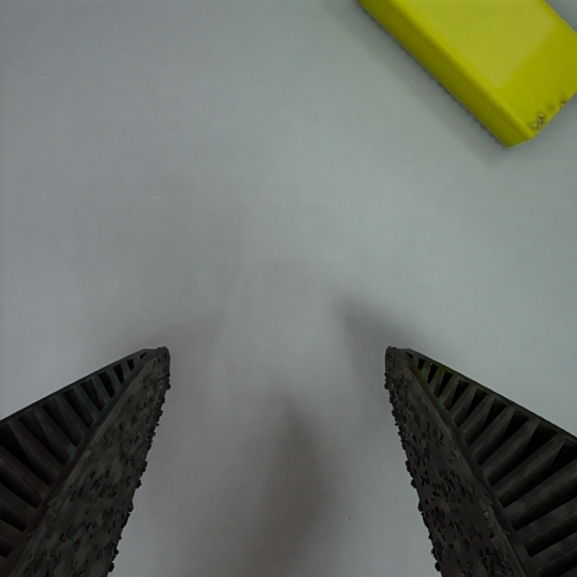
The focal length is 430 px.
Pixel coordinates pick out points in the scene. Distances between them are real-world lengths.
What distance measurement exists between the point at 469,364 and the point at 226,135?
0.379 ft

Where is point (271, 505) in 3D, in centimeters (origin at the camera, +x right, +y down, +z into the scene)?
(-0.6, 8.0, 15.9)

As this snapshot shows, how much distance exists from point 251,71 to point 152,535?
0.557 ft

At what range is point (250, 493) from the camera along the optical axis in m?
0.159

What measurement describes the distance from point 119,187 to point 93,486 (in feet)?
0.344

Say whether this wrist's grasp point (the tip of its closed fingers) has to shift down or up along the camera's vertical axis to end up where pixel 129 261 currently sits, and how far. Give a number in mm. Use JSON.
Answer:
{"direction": "up", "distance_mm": 24}

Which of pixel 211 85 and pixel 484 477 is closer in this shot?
pixel 484 477

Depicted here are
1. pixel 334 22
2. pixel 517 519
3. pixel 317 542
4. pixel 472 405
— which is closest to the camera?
pixel 517 519

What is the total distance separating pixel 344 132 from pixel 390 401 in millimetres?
91

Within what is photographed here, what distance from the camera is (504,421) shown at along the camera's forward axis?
0.233 feet

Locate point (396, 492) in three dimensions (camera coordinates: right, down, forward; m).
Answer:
(0.040, 0.075, 0.158)

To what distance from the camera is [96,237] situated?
0.147m

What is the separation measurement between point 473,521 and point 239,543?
0.125 m

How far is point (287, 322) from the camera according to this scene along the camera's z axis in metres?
0.151

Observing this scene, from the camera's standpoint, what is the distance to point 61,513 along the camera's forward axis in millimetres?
60

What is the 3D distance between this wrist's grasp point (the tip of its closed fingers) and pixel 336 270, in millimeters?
53

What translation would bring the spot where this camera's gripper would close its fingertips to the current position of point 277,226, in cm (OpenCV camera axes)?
(-0.1, -3.5, 4.3)

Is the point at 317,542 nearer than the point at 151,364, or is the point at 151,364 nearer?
the point at 151,364

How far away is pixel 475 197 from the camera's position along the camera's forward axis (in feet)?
0.475

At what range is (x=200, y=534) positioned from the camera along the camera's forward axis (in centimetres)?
16.1

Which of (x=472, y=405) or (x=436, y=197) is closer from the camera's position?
(x=472, y=405)

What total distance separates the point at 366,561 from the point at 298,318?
0.316 ft

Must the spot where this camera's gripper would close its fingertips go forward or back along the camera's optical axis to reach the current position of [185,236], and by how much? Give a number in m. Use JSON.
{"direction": "forward", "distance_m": 0.044}

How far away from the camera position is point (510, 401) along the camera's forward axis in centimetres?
7.5

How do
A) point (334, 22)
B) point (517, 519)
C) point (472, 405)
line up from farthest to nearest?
point (334, 22), point (472, 405), point (517, 519)

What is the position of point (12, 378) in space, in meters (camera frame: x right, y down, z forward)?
(-0.099, 0.032, 0.154)

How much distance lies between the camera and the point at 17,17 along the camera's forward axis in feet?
0.455
